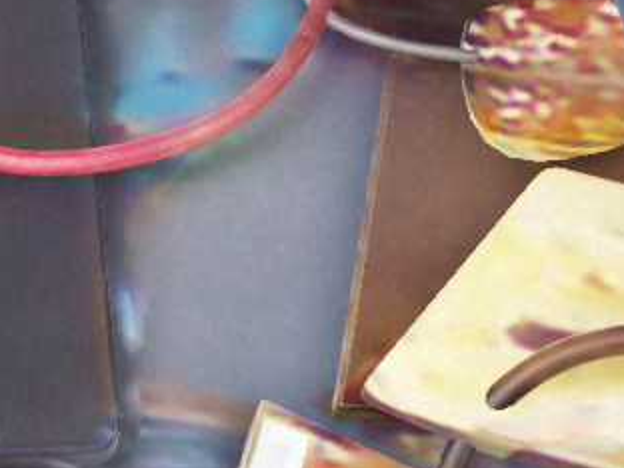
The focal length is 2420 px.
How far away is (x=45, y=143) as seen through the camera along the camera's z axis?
426 mm

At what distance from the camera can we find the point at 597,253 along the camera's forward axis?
432 mm

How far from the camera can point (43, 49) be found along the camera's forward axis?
43.4cm

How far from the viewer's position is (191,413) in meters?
0.420

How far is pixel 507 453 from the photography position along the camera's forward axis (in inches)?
16.36

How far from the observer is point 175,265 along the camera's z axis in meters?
0.432

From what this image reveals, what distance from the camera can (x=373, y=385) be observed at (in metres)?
0.413
